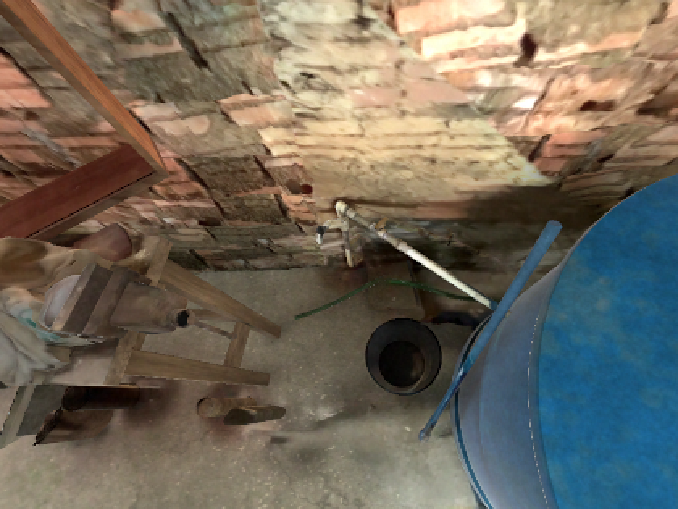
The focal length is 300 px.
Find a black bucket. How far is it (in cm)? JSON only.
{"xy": [414, 348], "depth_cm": 118.8}
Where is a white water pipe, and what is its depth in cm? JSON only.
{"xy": [452, 278], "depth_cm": 81.4}
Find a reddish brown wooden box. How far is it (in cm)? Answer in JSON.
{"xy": [126, 181], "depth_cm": 57.2}
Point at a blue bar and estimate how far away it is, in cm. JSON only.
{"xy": [485, 336], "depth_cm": 64.3}
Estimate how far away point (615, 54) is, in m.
0.576
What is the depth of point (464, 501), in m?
1.010
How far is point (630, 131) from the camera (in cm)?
74.6
